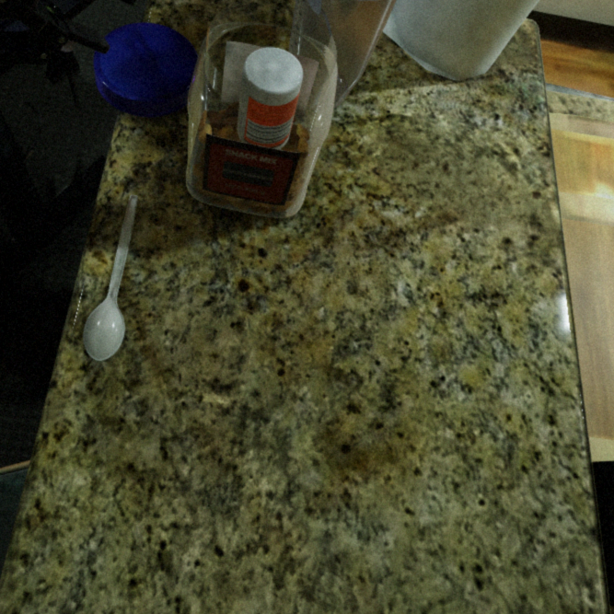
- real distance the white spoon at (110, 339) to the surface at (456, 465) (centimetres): 32.9
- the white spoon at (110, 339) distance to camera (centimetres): 51.9
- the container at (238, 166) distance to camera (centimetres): 52.5
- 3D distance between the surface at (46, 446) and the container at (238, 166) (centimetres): 29.0
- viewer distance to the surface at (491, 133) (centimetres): 70.8
